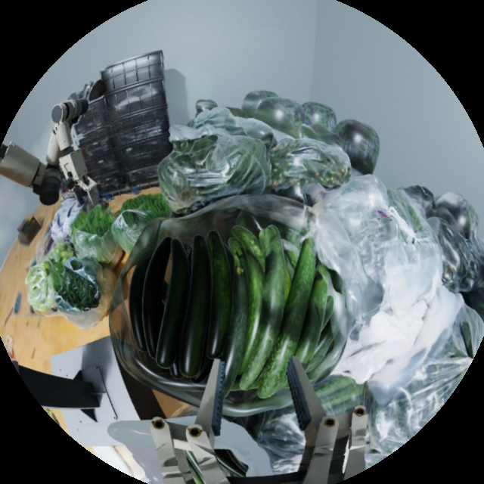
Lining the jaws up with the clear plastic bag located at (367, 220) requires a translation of 0.272 m right and 0.109 m up.
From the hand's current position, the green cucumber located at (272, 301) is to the right.
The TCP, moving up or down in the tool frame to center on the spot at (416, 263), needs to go 0.019 m up.
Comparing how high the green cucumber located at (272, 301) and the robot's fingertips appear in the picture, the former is higher.
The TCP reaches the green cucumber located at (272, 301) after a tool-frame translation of 0.037 m right, 0.021 m down and 0.153 m forward.
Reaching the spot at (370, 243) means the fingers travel 0.258 m right, 0.063 m up and 0.205 m forward.
